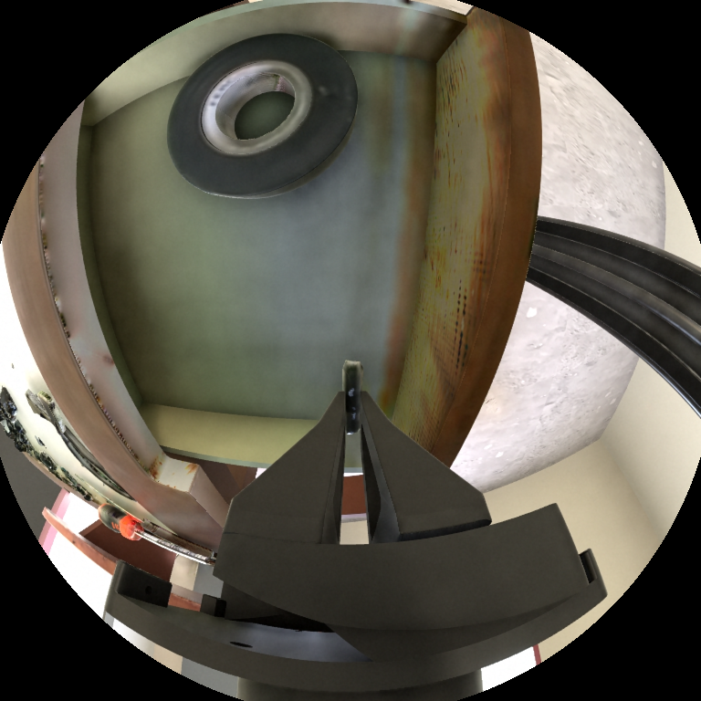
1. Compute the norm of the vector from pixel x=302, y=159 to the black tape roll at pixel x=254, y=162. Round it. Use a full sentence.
The real-world distance between pixel x=302, y=159 and the black tape roll at pixel x=254, y=162 is approximately 2 cm.
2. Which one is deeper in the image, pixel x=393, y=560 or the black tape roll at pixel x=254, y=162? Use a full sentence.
Depth comparison of the black tape roll at pixel x=254, y=162 and pixel x=393, y=560: the farther is the black tape roll at pixel x=254, y=162.
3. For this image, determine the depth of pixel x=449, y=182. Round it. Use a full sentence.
The z-distance from the camera to pixel x=449, y=182 is 7 cm.
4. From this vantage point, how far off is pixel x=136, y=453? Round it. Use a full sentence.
Pixel x=136, y=453 appears at a camera distance of 9 cm.
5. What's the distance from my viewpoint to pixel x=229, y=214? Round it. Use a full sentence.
The distance between the lens and pixel x=229, y=214 is 9 cm.
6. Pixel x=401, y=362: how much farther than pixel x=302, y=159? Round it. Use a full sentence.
The additional distance from the camera to pixel x=401, y=362, beyond pixel x=302, y=159, is 7 cm.
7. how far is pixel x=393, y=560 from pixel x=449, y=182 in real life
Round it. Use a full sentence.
The distance of pixel x=449, y=182 from pixel x=393, y=560 is about 11 cm.
